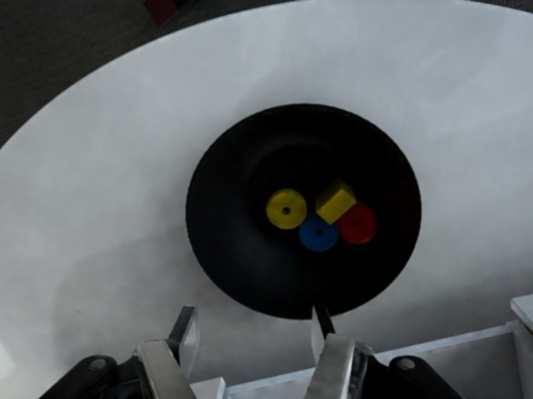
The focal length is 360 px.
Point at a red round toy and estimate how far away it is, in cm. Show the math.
Location: (345, 224)
Endpoints: (343, 238), (374, 211)
Apparent size = √((374 − 343)² + (238 − 211)²) = 41 px
Real size ≈ 3.5 cm
Distance = focal length × real size / apparent size = 360 × 3.5 / 41 = 30.7 cm
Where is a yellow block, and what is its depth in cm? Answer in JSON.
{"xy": [331, 198], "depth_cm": 29.1}
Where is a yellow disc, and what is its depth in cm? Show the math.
Location: (277, 210)
Endpoints: (266, 209), (306, 209)
Apparent size = 306 − 266 = 40 px
Real size ≈ 3.5 cm
Distance = focal length × real size / apparent size = 360 × 3.5 / 40 = 31.5 cm
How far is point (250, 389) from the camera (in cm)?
32.2
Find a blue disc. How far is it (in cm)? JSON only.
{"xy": [312, 221], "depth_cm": 32.1}
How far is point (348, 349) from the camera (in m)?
0.120
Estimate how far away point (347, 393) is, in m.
0.101
